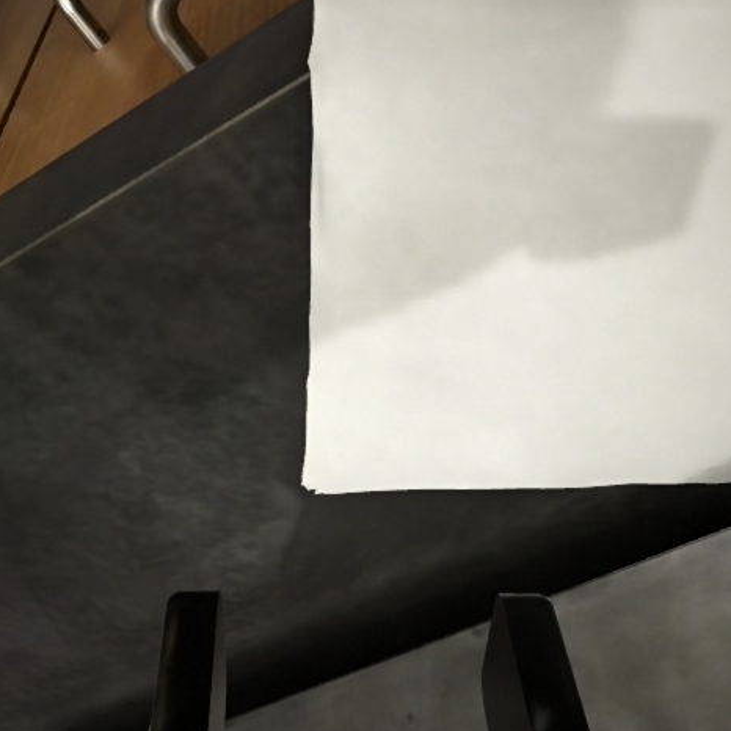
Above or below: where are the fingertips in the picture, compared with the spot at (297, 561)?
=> below
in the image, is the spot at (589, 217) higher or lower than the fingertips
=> higher
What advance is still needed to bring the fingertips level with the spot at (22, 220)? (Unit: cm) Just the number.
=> 12.0
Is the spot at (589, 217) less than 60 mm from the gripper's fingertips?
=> no
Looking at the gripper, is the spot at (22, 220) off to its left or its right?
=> left
